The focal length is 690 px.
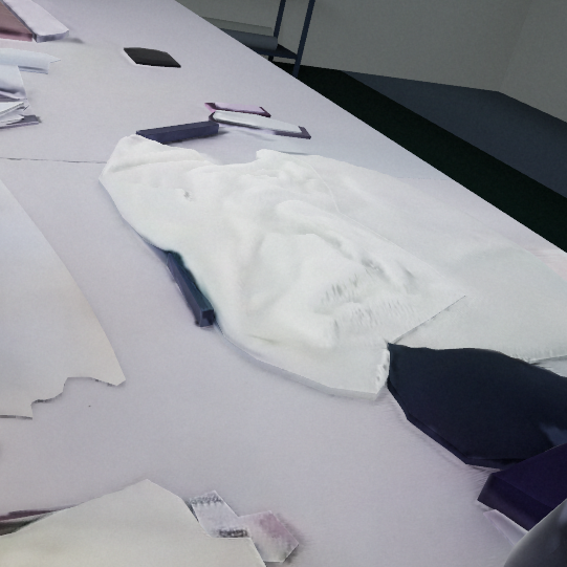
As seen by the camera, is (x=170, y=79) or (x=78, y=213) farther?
(x=170, y=79)

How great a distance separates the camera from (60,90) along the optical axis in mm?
1886

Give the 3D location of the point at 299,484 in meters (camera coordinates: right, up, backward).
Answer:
(0.018, -0.227, -0.788)

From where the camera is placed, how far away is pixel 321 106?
241.8 cm

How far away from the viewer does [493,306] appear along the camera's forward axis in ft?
4.193

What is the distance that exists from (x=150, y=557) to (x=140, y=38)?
250.7cm

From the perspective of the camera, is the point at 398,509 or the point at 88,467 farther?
the point at 398,509

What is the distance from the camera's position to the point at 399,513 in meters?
0.786

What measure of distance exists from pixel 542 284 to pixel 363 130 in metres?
1.007

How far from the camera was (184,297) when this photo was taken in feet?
3.535

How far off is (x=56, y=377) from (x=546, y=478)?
23.13 inches

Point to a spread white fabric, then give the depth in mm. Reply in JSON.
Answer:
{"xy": [470, 256], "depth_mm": 1454}

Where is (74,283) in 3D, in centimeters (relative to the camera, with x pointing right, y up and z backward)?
(-31.6, 0.0, -104.1)

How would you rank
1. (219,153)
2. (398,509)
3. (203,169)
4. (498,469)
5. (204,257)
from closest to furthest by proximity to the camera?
1. (398,509)
2. (498,469)
3. (204,257)
4. (203,169)
5. (219,153)

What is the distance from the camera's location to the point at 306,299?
1047 millimetres

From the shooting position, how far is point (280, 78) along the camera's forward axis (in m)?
2.680

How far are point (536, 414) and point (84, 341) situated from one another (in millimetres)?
613

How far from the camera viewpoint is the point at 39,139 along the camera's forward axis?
152.9 centimetres
